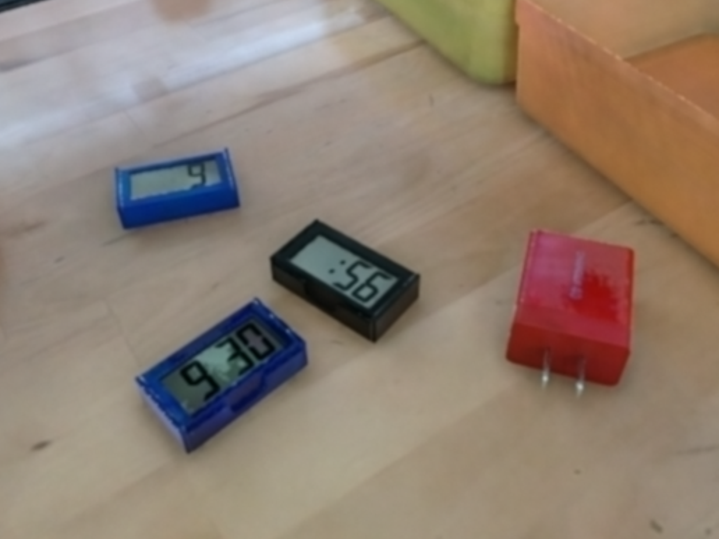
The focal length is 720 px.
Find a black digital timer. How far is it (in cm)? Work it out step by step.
Position in the image: (328, 266)
Edges: (287, 240), (403, 313)
Span in the image = √((403 − 287)² + (313 − 240)²) = 137 px
True span ≈ 6.3 cm
Depth = focal length × true span / span in the image = 720 × 6.3 / 137 = 33.1 cm
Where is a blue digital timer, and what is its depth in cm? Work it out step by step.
Position in the image: (204, 190)
Edges: (115, 199), (235, 178)
Span in the image = √((235 − 115)² + (199 − 178)²) = 122 px
True span ≈ 6.0 cm
Depth = focal length × true span / span in the image = 720 × 6.0 / 122 = 35.4 cm
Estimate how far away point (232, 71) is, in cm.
47.5
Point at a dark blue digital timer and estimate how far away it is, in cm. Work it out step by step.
Position in the image: (198, 407)
Edges: (158, 419), (286, 323)
Span in the image = √((286 − 158)² + (419 − 323)²) = 160 px
True span ≈ 6.2 cm
Depth = focal length × true span / span in the image = 720 × 6.2 / 160 = 27.9 cm
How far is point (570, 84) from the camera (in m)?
0.376
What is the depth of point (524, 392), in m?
0.286
